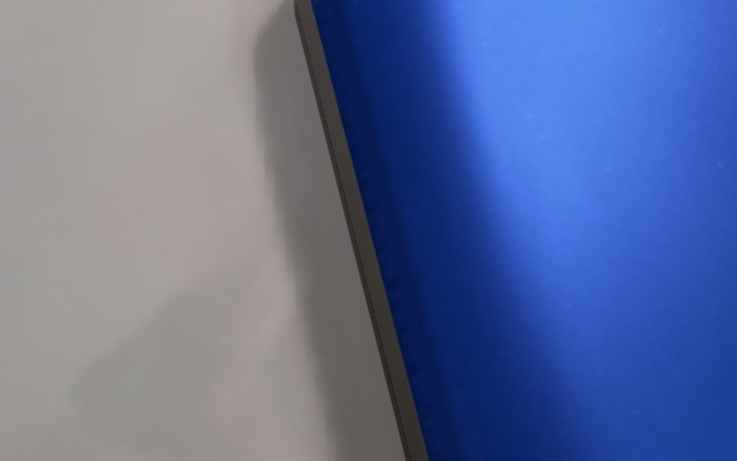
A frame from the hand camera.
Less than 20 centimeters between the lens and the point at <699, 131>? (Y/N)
Y
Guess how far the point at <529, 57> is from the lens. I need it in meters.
0.149 meters
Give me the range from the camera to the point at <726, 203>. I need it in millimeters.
146 millimeters
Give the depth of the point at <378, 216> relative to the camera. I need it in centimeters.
14.4 centimeters
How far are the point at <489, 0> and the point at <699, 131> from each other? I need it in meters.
0.036 meters
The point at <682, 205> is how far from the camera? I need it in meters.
0.145 meters
